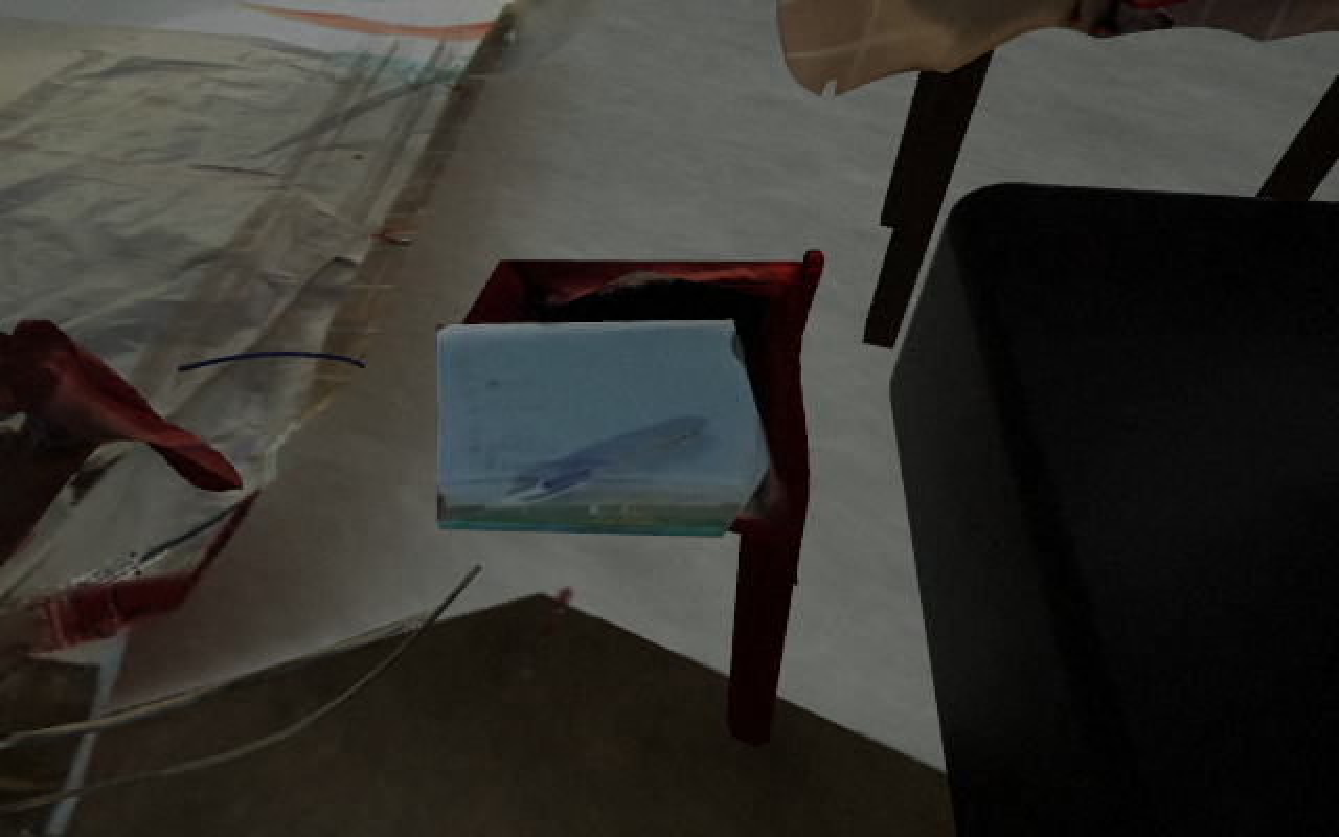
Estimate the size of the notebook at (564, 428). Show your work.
True size ≈ 20.5 cm
Endpoints: (437, 428), (761, 428)
Size in pixels = 761 − 437 = 324 px
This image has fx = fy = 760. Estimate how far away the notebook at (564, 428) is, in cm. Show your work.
Depth = focal length × true size / size in pixels = 760 × 20.5 / 324 = 48.1 cm
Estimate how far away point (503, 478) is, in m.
0.460
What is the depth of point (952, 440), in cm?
59.2
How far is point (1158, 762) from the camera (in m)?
0.352
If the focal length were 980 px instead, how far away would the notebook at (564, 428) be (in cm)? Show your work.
Depth = focal length × true size / size in pixels = 980 × 20.5 / 324 = 62.0 cm
